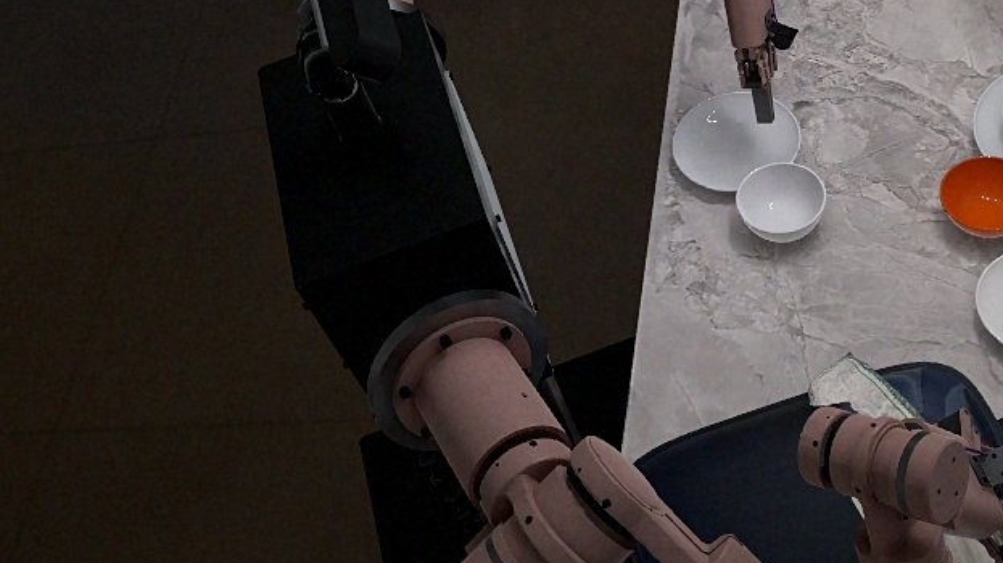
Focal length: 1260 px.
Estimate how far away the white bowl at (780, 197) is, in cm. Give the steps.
True span ≈ 11.3 cm
Edge pixels: (736, 202), (825, 202)
Apparent span = 825 − 736 = 89 px
Distance = focal length × true span / apparent span = 1260 × 11.3 / 89 = 160.0 cm
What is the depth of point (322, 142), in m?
1.193
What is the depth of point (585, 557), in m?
0.913
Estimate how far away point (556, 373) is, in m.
2.063
